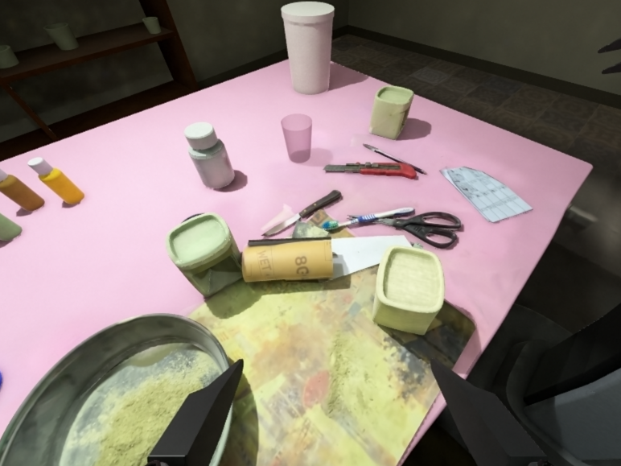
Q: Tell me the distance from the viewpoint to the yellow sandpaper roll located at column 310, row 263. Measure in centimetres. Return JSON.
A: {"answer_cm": 37.4}
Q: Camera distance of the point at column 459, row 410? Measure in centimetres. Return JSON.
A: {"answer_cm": 10.9}
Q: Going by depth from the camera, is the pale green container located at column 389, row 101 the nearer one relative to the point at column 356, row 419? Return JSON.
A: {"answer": false}
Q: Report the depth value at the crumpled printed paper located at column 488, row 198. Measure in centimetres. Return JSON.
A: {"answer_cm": 49.6}
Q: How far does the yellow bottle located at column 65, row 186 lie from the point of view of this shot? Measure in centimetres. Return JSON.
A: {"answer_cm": 51.4}
